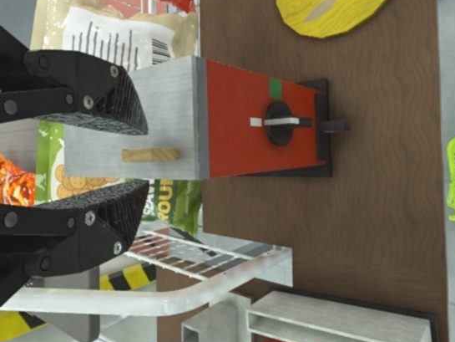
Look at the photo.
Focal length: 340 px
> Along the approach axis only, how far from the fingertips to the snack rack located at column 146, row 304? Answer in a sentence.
That'd be 3.3 inches.
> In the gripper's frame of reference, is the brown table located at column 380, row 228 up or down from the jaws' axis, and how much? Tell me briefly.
Target offset 2.8 inches down.
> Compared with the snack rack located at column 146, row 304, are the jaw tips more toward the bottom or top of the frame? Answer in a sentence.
The jaw tips are closer to the top edge than the snack rack located at column 146, row 304.
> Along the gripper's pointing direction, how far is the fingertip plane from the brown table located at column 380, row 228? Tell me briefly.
5.7 inches or so.
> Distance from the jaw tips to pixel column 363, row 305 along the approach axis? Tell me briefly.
Around 5.9 inches to go.
